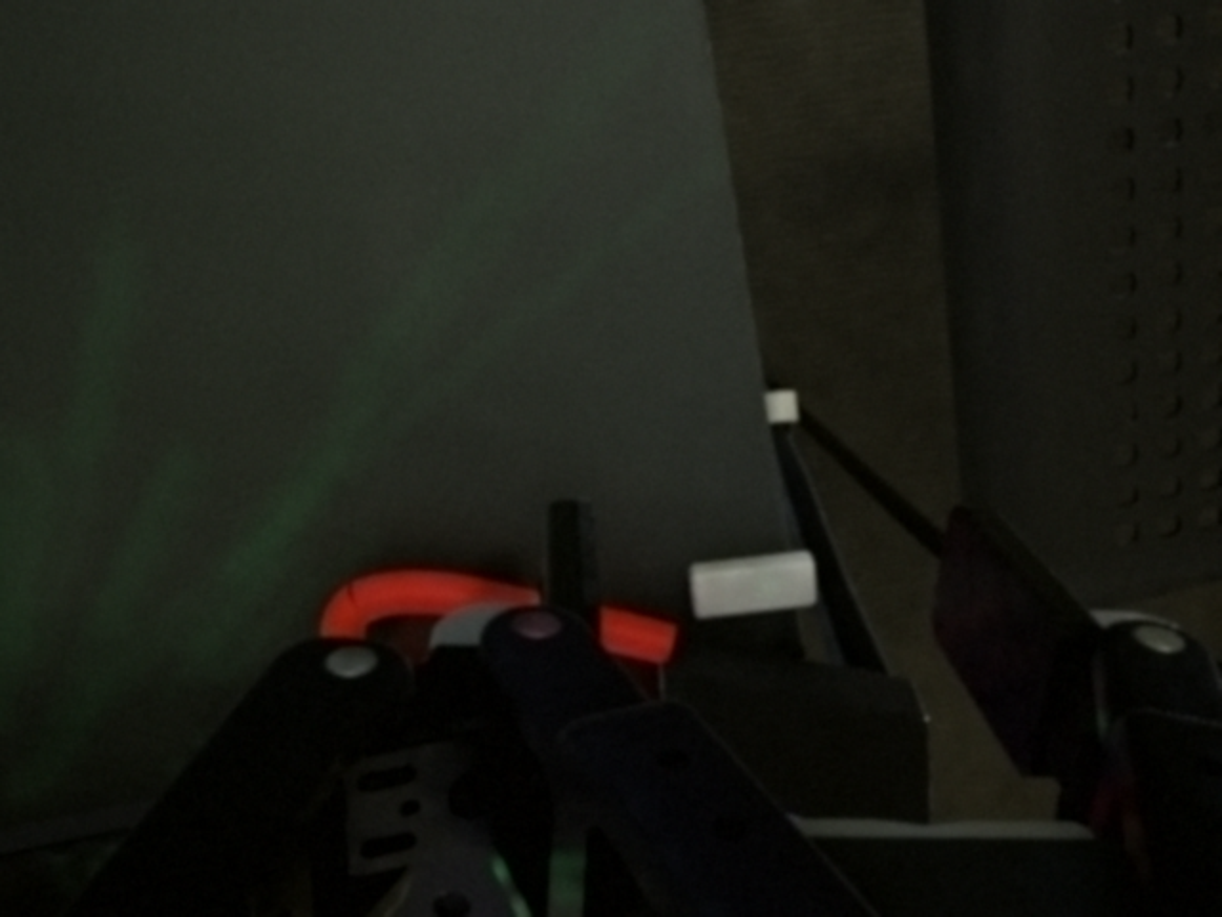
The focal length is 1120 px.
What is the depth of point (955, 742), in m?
1.148
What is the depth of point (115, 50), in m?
0.172
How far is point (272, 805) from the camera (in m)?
0.090
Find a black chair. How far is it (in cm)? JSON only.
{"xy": [1022, 199], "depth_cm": 51.8}
